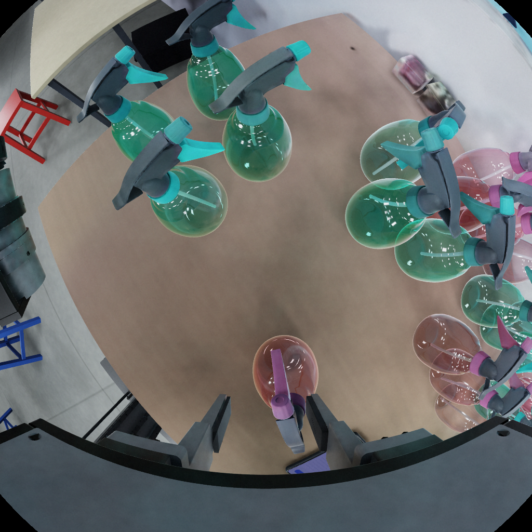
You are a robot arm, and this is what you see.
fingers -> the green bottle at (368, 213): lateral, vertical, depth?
right 109 mm, up 155 mm and forward 89 mm
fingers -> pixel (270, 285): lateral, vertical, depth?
right 5 mm, up 87 mm and forward 196 mm
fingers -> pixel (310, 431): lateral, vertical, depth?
right 78 mm, down 174 mm and forward 251 mm
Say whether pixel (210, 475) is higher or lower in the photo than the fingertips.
lower
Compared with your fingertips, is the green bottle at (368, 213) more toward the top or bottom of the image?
top
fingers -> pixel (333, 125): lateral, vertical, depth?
right 101 mm, up 324 mm and forward 142 mm
